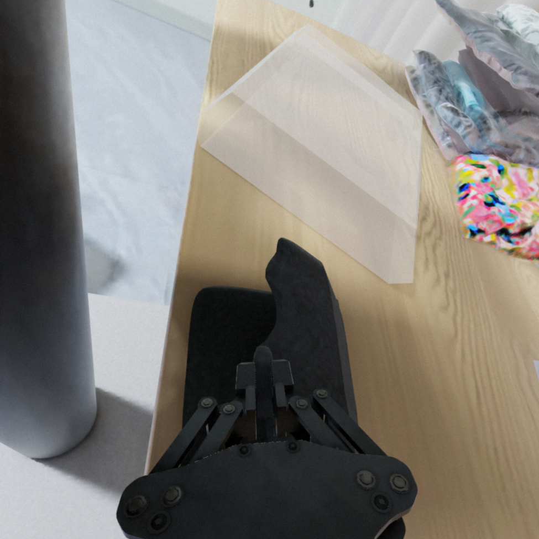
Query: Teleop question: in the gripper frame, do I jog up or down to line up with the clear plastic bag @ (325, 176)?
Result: Up.
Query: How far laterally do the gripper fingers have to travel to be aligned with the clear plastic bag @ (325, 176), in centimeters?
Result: Right 8.7 cm.
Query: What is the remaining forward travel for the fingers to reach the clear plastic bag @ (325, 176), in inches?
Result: Roughly 11.1 in.
